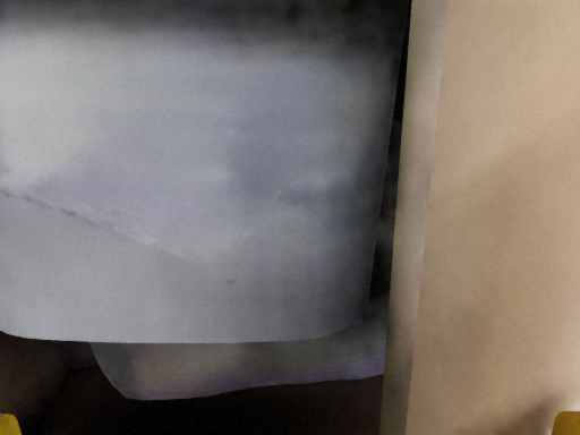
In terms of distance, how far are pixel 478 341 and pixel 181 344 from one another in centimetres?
36.6

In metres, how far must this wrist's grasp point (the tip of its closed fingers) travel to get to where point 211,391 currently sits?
0.357

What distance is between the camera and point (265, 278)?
26.4cm

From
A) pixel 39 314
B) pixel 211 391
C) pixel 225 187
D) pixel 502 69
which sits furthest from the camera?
pixel 211 391

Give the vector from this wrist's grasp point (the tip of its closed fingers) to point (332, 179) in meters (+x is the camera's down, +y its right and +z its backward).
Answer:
(-0.058, 0.022, -0.157)

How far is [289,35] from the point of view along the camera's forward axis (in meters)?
0.217

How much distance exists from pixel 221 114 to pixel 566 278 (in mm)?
175

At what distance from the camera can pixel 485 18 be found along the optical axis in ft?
0.153

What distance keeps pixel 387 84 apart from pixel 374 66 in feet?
0.054

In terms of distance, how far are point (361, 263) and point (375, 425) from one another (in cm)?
22.0

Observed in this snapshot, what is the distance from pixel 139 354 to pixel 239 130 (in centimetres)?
25.2

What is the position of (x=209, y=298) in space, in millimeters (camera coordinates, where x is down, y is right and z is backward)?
(42, -42, -265)

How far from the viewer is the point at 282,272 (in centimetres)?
26.4

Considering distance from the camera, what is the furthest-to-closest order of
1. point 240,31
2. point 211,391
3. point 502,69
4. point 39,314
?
point 211,391, point 39,314, point 240,31, point 502,69

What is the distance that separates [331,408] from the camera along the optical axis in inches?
18.13

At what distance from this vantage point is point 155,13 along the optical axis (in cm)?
20.8

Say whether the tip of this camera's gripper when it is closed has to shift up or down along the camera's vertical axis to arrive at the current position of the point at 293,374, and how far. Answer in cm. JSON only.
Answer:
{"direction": "down", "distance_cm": 9.3}

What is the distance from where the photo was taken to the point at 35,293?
0.853 ft

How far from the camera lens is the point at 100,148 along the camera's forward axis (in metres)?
0.230

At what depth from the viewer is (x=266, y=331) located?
277mm

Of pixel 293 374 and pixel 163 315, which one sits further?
pixel 293 374

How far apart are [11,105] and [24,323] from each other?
4.53 inches

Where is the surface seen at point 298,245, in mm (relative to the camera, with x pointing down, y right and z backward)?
(14, 4, -259)

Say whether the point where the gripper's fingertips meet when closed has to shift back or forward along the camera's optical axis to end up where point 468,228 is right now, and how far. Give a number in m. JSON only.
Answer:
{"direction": "back", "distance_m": 0.036}

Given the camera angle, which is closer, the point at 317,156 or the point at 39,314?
the point at 317,156

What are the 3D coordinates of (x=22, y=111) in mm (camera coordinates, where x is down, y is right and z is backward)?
(-46, -117, -223)

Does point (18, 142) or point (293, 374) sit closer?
point (18, 142)
